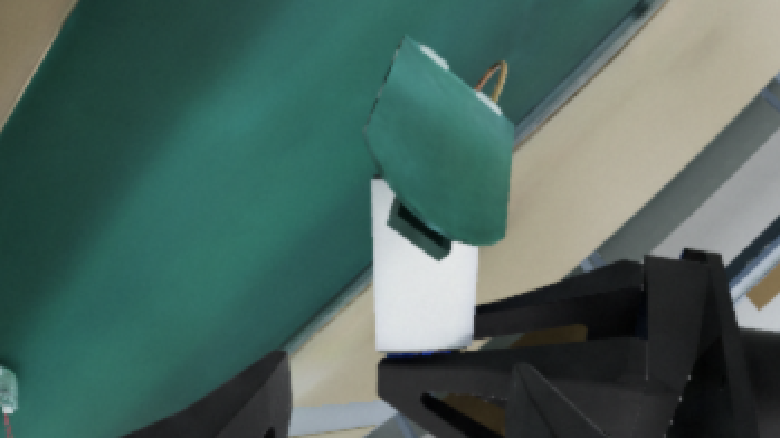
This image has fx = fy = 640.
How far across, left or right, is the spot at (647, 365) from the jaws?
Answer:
Right by 0.059 meters
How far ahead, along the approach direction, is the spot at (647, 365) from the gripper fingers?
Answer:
About 0.026 meters
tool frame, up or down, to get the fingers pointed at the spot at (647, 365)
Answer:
Down
